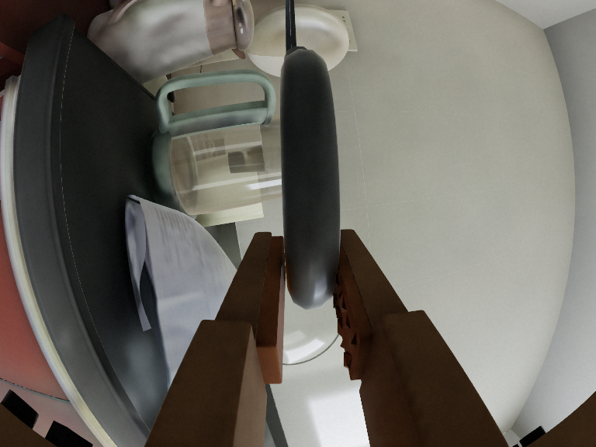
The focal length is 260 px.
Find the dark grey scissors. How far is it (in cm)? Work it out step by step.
Position in the image: (310, 253)
Edge pixels: (280, 155), (338, 153)
Size in the image = √((338 − 280)² + (155 − 153)²) = 58 px
Real size ≈ 1.1 cm
Depth = focal length × real size / size in the image = 260 × 1.1 / 58 = 4.9 cm
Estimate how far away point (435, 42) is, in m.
0.729
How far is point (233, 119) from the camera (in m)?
0.296
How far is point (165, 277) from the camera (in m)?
0.207
